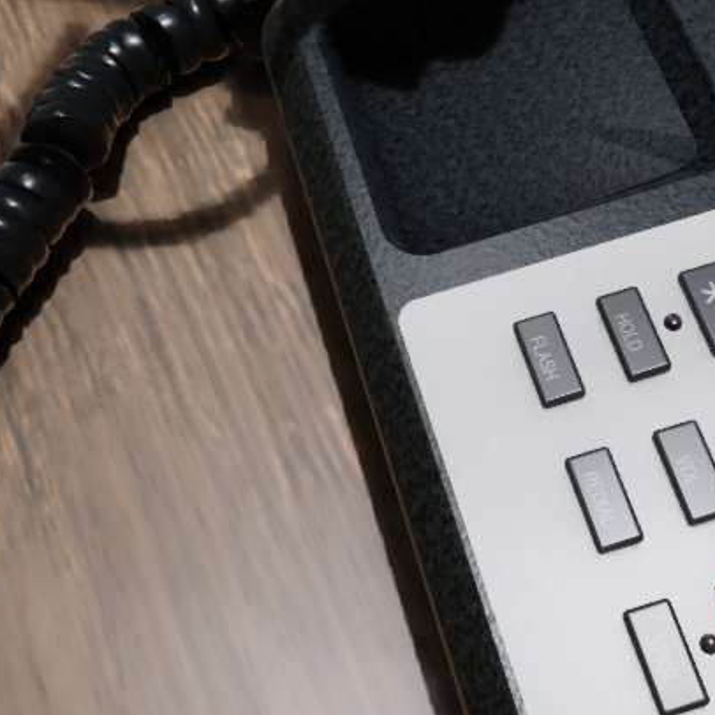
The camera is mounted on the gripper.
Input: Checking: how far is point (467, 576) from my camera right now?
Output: 16.1 cm
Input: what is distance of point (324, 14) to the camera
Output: 20.2 cm
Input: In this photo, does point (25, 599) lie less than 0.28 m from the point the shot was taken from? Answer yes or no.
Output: yes
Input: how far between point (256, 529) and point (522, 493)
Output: 5.2 cm
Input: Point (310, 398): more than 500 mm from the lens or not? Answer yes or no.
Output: no
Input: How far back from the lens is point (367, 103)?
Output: 20.7 cm
